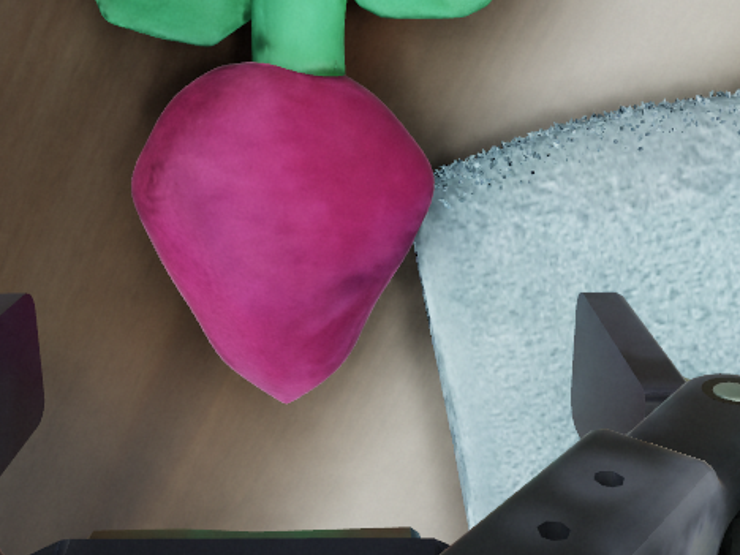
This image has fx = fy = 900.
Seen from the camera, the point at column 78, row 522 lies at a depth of 25 cm.
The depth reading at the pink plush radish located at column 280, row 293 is 18 cm.
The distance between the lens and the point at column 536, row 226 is 20 cm.
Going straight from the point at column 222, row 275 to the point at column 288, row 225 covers 2 cm.
